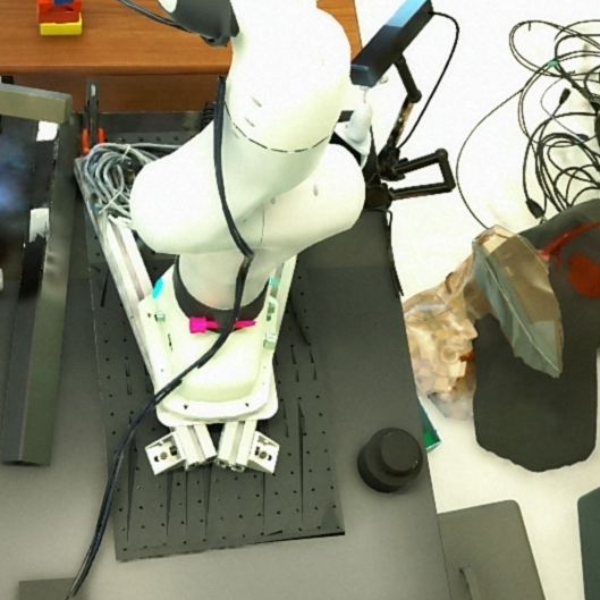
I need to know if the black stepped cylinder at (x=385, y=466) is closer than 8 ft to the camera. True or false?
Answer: True
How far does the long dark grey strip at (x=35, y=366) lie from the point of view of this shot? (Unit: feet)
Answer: 5.1 ft
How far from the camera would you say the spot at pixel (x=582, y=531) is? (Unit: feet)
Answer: 8.0 ft
